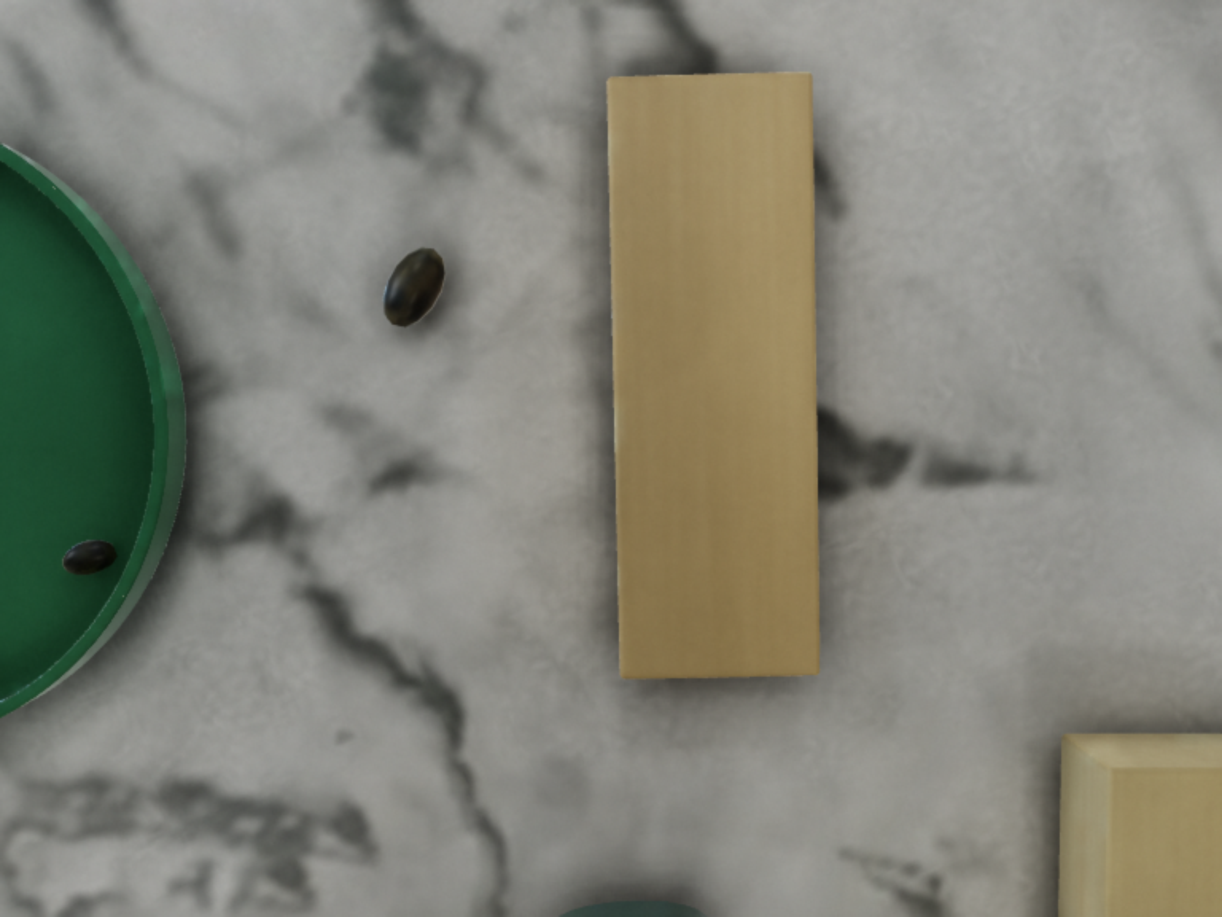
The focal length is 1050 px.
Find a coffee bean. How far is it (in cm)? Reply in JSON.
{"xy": [85, 561], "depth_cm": 14.2}
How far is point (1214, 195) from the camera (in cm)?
14.3
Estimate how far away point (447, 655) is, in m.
0.147
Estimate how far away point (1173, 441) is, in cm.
14.5
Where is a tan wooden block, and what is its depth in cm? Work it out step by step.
Pixel: (735, 429)
Opposite edges: (709, 74), (720, 676)
Apparent size = sqrt((720 - 709)**2 + (676 - 74)**2) = 602 px
Real size ~ 7.4 cm
Distance from the camera = focal length * real size / apparent size = 1050 * 7.4 / 602 = 12.9 cm
